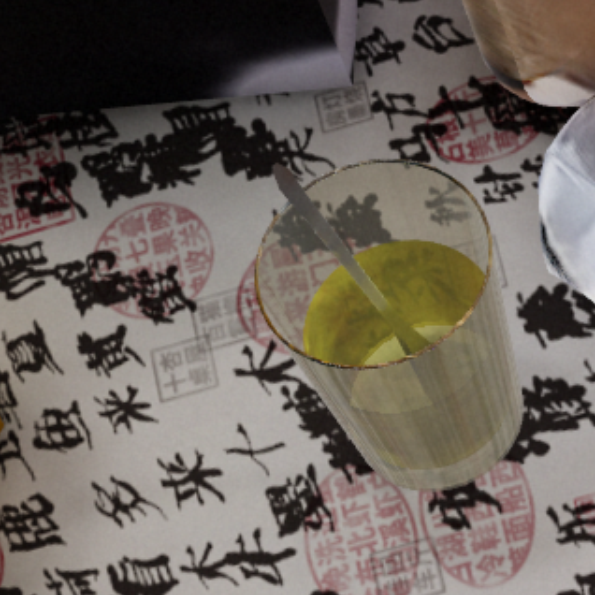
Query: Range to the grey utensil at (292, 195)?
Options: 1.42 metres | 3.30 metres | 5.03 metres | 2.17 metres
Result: 1.42 metres
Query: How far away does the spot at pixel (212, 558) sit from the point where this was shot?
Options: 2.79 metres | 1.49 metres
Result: 1.49 metres
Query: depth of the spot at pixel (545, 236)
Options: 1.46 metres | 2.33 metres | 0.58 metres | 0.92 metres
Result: 1.46 metres
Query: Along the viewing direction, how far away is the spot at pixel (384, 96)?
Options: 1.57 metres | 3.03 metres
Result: 1.57 metres
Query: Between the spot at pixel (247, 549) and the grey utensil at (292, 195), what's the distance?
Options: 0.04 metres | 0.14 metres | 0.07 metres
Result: 0.14 metres
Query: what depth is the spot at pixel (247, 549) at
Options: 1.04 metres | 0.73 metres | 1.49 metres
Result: 1.49 metres
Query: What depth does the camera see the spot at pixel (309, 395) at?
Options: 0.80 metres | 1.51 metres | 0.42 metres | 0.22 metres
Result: 1.51 metres
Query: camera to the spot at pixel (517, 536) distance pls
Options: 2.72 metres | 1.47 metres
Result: 1.47 metres
